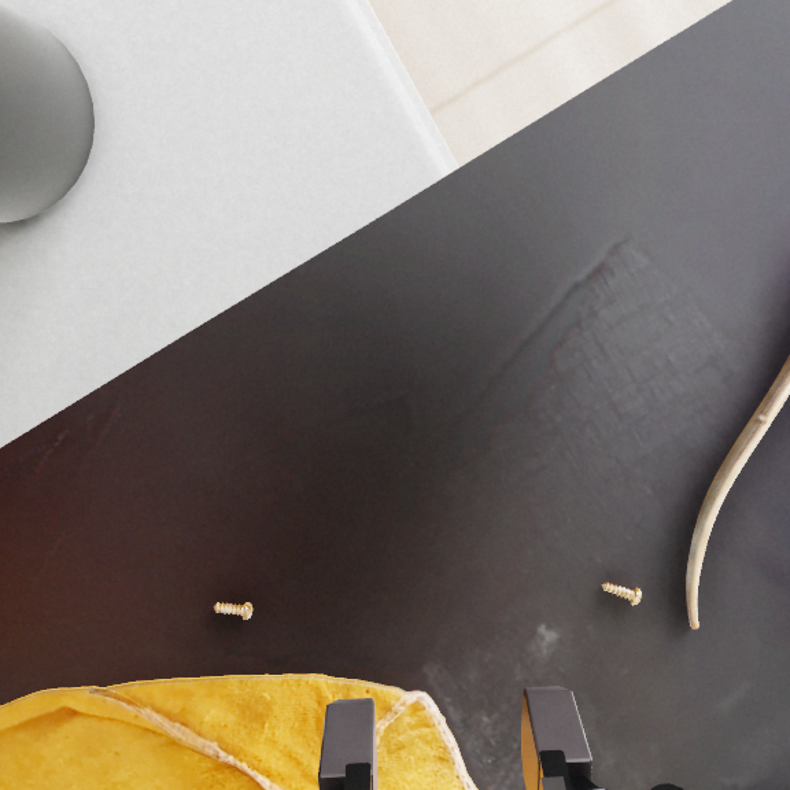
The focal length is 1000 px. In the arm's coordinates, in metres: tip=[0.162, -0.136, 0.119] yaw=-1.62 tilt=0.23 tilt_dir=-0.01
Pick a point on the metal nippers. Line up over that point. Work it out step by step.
Metal nippers: at (772, 408)
Where the gripper would land: (437, 600)
Gap right in the picture ≈ 0.075 m
Gap up in the picture ≈ 0.044 m
Picture right, in the arm's axes = (cos(yaw), sin(yaw)) = (cos(-1.62), sin(-1.62)) = (-0.049, -0.999)
Picture up, in the arm's axes = (-sin(yaw), cos(yaw)) = (0.999, -0.049)
Move = gap right × picture right + gap up × picture up = 0.075 × (-0.049, -0.999) + 0.044 × (0.999, -0.049) = (0.040, -0.077) m
Target = tip + move = (0.162, -0.136) + (0.040, -0.077) = (0.202, -0.213) m
Length of the move = √(0.040² + (-0.077)²) = 0.087 m
Lined up before moving (within 0.02 m)? 0.087 ≥ 0.02, so no
